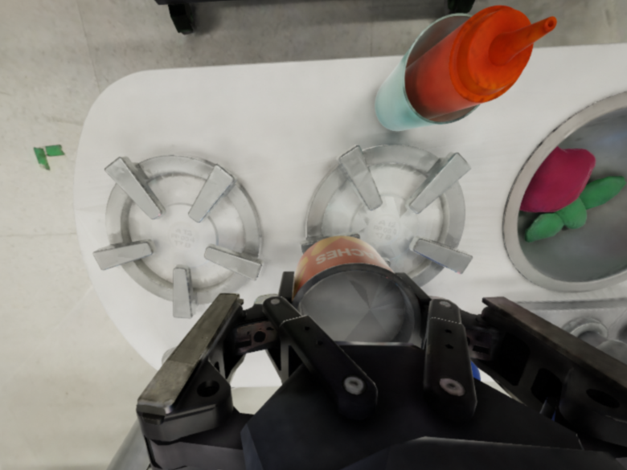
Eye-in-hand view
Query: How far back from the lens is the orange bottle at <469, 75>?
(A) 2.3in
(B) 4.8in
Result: (B) 4.8in
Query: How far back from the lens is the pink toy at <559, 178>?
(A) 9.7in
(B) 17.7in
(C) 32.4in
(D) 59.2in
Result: (A) 9.7in
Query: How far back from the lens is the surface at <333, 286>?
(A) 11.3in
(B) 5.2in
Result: (B) 5.2in
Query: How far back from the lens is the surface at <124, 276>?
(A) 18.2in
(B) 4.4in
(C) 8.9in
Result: (C) 8.9in
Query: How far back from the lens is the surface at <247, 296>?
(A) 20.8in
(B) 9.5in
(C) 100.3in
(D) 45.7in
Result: (B) 9.5in
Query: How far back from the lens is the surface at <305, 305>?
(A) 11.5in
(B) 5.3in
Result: (B) 5.3in
